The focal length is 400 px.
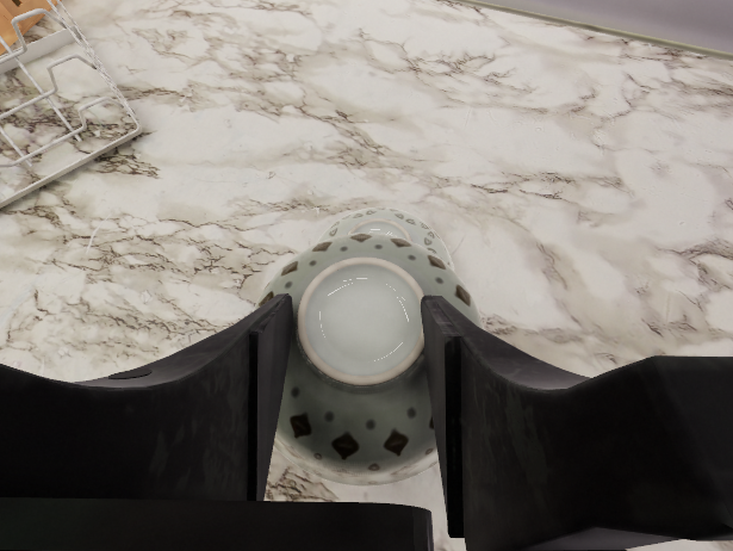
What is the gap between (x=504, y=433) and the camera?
70mm

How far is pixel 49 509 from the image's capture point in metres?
0.03

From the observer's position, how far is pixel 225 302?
314mm

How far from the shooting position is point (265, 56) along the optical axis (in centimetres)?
42.5

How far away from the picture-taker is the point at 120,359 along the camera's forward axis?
300 mm

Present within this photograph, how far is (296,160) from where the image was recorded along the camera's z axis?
36.7 centimetres

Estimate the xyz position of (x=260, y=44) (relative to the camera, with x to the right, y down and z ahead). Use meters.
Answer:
(-0.115, -0.250, 0.433)

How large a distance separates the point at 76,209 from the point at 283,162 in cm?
18.6

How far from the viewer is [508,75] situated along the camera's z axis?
0.40 m

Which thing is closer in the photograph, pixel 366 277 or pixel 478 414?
pixel 478 414

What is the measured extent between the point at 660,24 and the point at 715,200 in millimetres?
231

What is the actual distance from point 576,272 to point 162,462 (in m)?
0.31

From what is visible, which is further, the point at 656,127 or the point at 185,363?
the point at 656,127

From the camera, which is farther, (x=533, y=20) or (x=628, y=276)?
(x=533, y=20)

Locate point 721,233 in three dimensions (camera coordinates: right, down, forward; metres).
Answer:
(0.282, -0.034, 0.315)

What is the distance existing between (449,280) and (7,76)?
0.54 m

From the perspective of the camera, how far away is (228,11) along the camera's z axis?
459 mm

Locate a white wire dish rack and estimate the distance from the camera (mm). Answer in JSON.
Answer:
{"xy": [49, 42], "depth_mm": 438}
